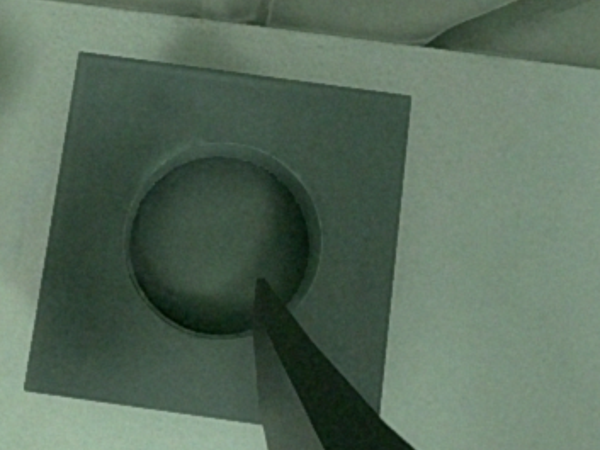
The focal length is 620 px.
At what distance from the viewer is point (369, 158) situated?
16.9cm

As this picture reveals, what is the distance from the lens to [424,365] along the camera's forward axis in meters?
0.249

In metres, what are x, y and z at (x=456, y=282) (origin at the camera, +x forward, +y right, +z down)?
(0.255, 0.058, 0.022)

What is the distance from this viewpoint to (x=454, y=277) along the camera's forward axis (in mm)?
255

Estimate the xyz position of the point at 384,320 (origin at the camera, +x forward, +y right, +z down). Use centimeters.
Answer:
(16.5, 2.0, 2.4)

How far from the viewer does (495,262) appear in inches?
10.19

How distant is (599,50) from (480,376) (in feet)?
0.433

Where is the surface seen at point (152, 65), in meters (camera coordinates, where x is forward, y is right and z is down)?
(0.161, -0.040, -0.043)

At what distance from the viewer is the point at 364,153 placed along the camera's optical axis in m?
0.169

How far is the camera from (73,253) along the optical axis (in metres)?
0.152

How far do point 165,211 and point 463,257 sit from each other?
13.1cm

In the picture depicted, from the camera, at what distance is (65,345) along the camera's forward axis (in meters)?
0.149

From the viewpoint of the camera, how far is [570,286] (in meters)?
0.263

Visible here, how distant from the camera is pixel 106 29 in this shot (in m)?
0.240

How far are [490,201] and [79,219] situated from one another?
169mm
